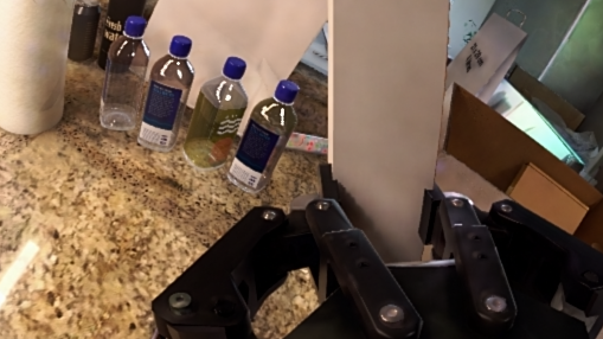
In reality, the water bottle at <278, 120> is 6.1 centimetres wide.
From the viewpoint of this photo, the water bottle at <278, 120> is 49.3 centimetres away.
